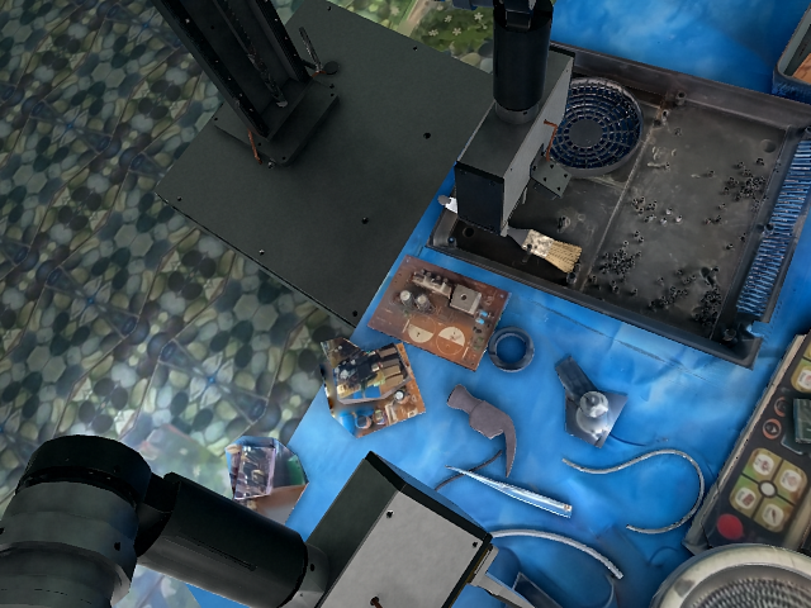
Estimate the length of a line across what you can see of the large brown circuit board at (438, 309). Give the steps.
True size ≈ 10.0 cm
Endpoints: (422, 349), (455, 272)
Size in pixels = √((455 - 422)² + (349 - 272)²) = 84 px
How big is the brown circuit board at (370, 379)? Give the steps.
True size ≈ 10.5 cm
Endpoints: (325, 394), (410, 366)
Size in pixels = √((410 - 325)² + (394 - 366)²) = 89 px
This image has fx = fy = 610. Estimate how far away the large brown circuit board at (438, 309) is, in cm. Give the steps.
Distance = focal length · true size / size in pixels = 610 · 10.0 / 84 = 72.6 cm
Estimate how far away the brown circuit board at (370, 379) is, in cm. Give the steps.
Distance = focal length · true size / size in pixels = 610 · 10.5 / 89 = 72.0 cm
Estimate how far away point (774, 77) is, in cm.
68.6
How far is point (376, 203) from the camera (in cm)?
103.9
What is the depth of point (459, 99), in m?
1.07
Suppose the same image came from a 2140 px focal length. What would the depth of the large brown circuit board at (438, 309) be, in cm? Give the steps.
Distance = focal length · true size / size in pixels = 2140 · 10.0 / 84 = 254.8 cm
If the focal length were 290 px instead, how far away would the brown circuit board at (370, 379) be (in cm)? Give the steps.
Distance = focal length · true size / size in pixels = 290 · 10.5 / 89 = 34.2 cm
